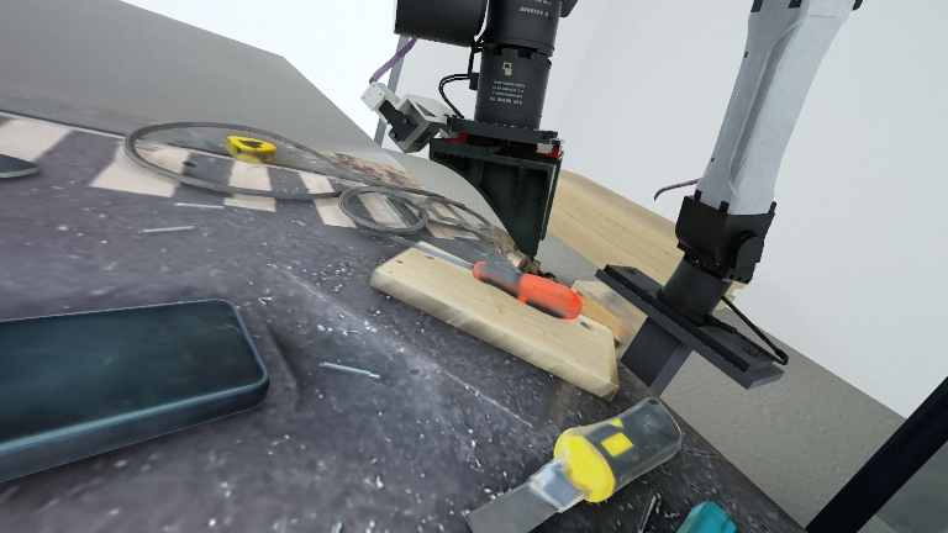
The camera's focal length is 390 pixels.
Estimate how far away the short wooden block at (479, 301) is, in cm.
34.0
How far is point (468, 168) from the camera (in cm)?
32.4
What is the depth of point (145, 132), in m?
0.425
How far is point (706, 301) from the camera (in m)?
0.467
